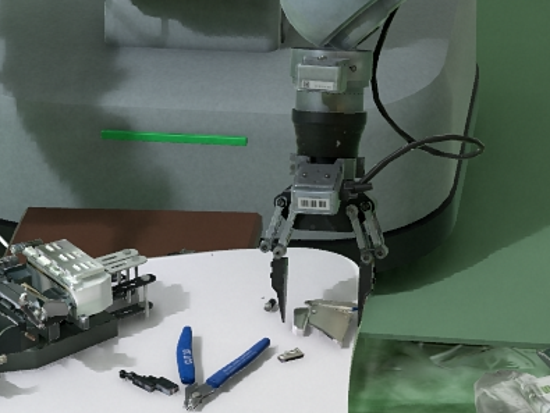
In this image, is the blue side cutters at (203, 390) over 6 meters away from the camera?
No
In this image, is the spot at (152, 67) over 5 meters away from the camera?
No
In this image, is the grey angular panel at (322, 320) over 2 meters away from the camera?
Yes
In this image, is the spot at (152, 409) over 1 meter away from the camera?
Yes
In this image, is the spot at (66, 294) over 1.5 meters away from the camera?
Yes
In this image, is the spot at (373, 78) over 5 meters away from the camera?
No
